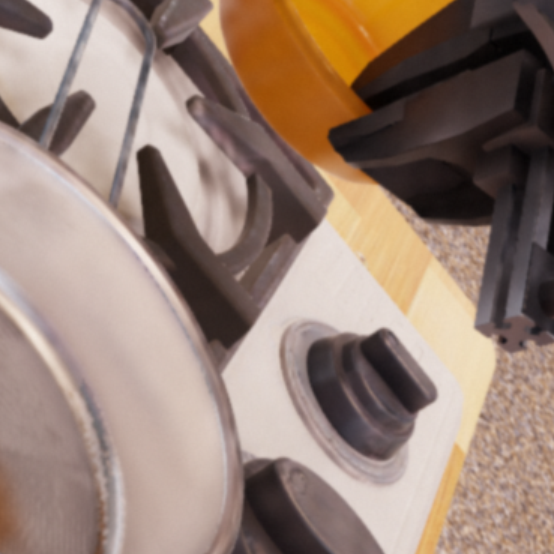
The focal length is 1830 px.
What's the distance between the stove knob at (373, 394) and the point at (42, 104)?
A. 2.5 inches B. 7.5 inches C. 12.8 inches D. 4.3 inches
D
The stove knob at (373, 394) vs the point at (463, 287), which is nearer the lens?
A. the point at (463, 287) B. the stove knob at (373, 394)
B
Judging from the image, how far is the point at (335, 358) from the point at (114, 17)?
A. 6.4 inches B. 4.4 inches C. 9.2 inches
B
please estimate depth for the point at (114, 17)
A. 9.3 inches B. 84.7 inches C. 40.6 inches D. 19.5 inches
D
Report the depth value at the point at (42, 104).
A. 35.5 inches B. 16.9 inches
B
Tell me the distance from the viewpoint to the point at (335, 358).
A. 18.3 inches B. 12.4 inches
A
